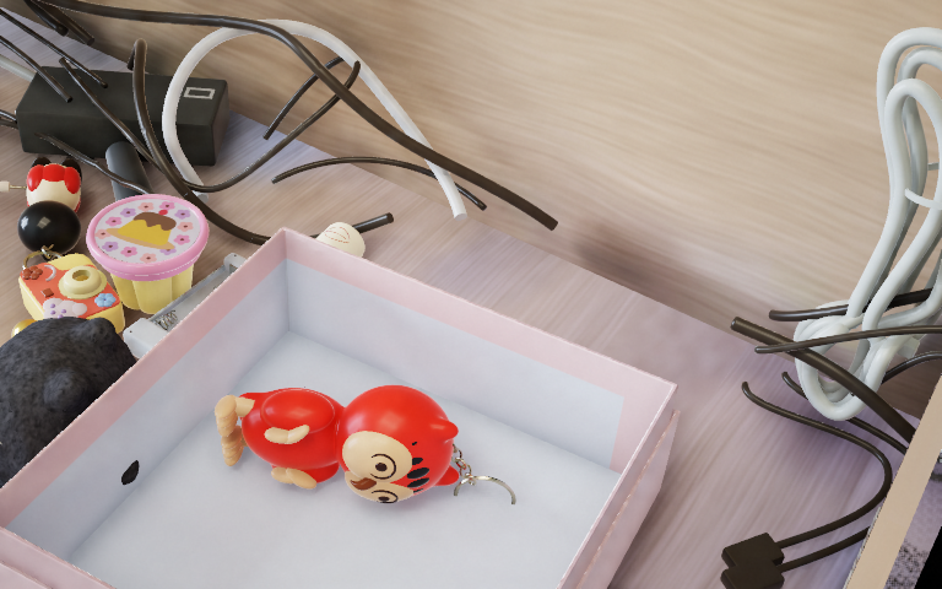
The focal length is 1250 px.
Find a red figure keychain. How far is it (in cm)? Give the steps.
Location: (390, 439)
Endpoints: (365, 498), (366, 391)
Span in pixels = sqrt((366 - 365)**2 + (498 - 391)**2) = 107 px
Real span ~ 4.4 cm
Distance from the camera = focal length * real span / span in pixels = 1250 * 4.4 / 107 = 51.4 cm
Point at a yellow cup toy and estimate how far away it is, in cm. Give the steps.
Location: (137, 243)
Endpoints: (124, 198), (185, 292)
Span in pixels = sqrt((185 - 124)**2 + (292 - 198)**2) = 112 px
Real span ~ 5.5 cm
Distance from the camera = focal length * real span / span in pixels = 1250 * 5.5 / 112 = 61.4 cm
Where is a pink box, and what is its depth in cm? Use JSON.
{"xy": [608, 567], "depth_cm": 49.2}
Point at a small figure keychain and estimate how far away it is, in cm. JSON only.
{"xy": [53, 203], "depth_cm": 63.0}
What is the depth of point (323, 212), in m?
0.683
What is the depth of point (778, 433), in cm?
58.2
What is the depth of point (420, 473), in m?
0.506
